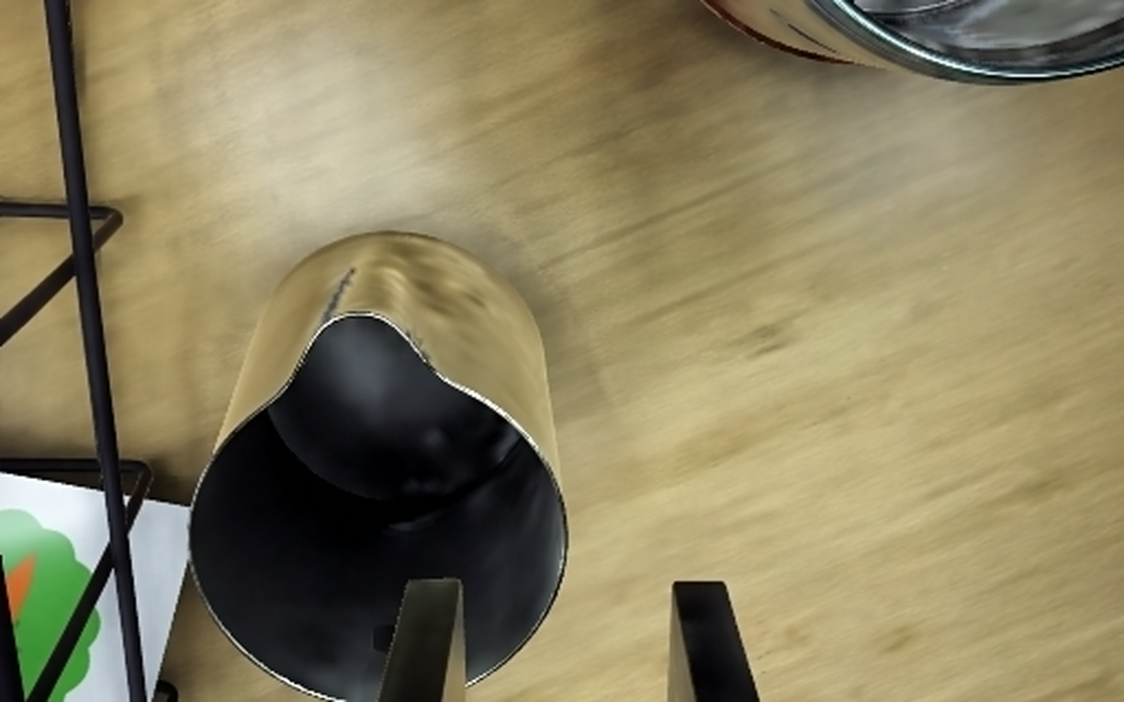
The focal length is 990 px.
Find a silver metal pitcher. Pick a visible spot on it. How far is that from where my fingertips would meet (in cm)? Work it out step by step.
Where the fingertips would meet: pixel (567, 635), depth: about 14.0 cm
Silver metal pitcher: pixel (308, 470), depth: about 26.3 cm
Ahead = object depth - fingertip depth = 26.3 - 14.0 = 12.3 cm
Right of the fingertips: about -6.8 cm
Down from the fingertips: about -0.8 cm
Distance = sqrt(ahead^2 + right^2 + down^2) = sqrt(12.3^2 + (-6.8)^2 + (-0.8)^2) = 14.1 cm
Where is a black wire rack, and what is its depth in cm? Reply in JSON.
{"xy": [62, 62], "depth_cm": 17.9}
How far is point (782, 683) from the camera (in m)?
0.302
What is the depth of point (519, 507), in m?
0.235
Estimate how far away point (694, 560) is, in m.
0.285
